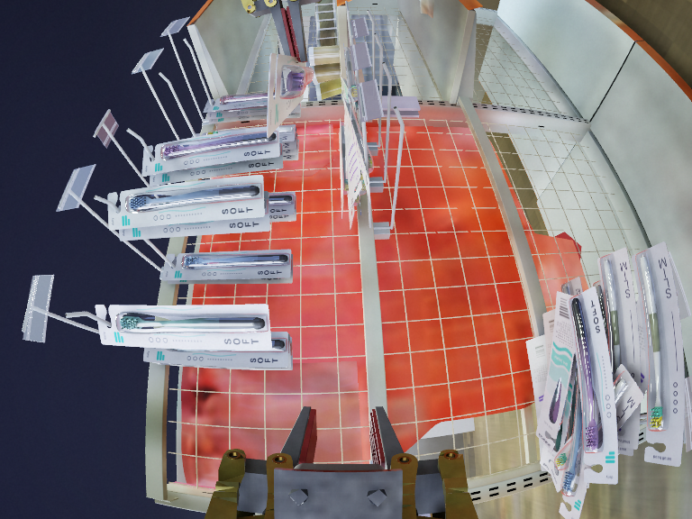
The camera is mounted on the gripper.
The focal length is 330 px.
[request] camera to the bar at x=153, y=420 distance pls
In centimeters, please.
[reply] Around 43.8 cm
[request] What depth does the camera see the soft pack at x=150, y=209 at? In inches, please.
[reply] Around 14.7 in
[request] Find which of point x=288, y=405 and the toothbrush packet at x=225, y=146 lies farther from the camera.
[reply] Point x=288, y=405
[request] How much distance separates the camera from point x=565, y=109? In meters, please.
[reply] Around 0.939 m
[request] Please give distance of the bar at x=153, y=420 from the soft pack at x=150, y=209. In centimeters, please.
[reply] Around 33.8 cm
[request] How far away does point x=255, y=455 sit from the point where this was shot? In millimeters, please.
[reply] Around 503 mm
